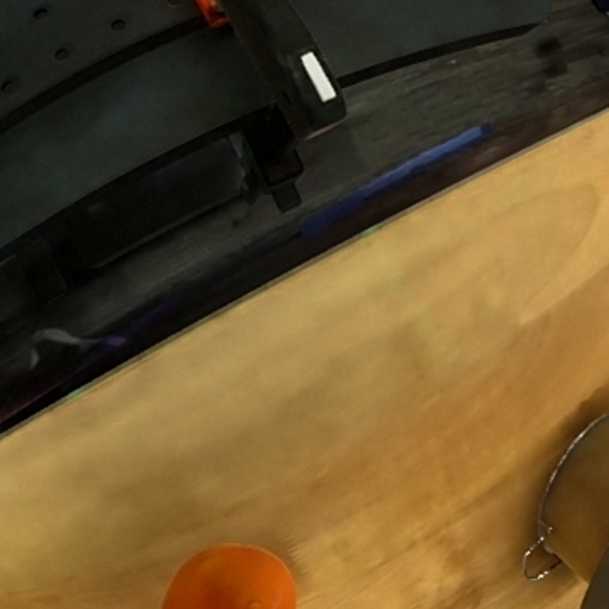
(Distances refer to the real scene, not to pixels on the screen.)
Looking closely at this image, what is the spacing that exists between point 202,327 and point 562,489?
0.204m

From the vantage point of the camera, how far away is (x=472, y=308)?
0.190 m

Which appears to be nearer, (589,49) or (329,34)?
(329,34)

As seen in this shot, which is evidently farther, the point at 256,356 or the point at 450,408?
the point at 450,408

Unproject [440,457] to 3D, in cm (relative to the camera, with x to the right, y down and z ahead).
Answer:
(6.6, 6.9, 19.5)

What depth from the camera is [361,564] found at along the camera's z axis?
19.3 centimetres

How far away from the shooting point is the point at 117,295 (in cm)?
84.6

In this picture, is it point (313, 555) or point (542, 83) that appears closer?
point (313, 555)

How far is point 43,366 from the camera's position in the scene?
0.823m

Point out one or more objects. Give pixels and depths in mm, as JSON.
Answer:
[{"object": "orange toy duck", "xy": [215, 601], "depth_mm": 81}]

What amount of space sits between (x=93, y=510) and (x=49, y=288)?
0.683 meters

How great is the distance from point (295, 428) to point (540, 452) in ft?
0.451

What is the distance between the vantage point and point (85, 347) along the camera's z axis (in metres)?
0.841

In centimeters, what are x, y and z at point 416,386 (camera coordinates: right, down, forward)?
(4.9, 3.4, 18.8)

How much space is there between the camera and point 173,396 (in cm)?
16.7

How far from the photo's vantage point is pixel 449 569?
0.205 m

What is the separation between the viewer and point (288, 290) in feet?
0.565

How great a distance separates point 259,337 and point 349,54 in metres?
0.130
